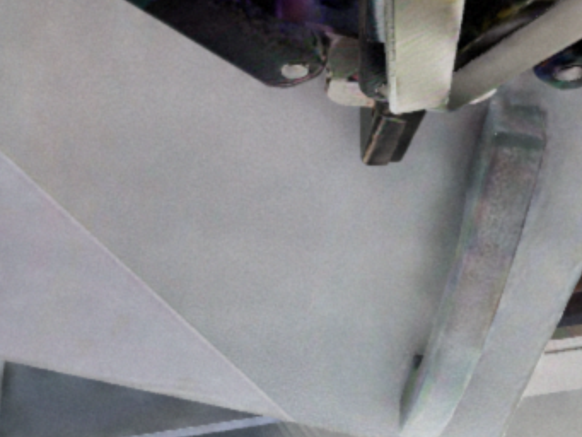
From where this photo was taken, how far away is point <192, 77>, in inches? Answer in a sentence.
Looking through the camera, point <192, 77> is about 7.2 inches away.
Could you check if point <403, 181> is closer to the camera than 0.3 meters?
yes
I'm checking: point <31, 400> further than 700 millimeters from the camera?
no
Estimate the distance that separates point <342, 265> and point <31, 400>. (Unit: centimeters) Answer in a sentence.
The estimated distance from point <31, 400> to point <342, 265> is 25.9 centimeters.
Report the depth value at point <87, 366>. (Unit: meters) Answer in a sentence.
Point <87, 366> appears at a camera distance of 0.274 meters.
